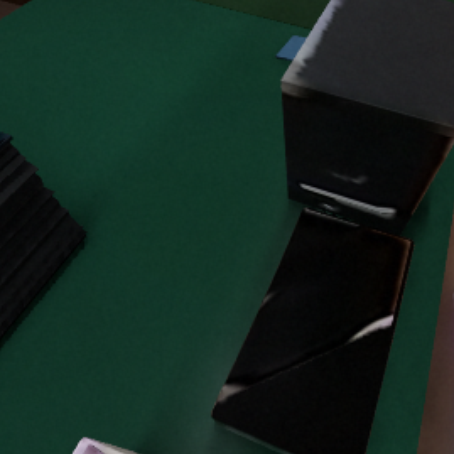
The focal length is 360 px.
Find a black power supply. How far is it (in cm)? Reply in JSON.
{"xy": [331, 343], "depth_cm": 35.0}
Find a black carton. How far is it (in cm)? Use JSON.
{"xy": [353, 130], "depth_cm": 34.4}
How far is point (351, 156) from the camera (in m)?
0.37
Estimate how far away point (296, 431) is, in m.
0.31
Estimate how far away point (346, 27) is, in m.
0.35
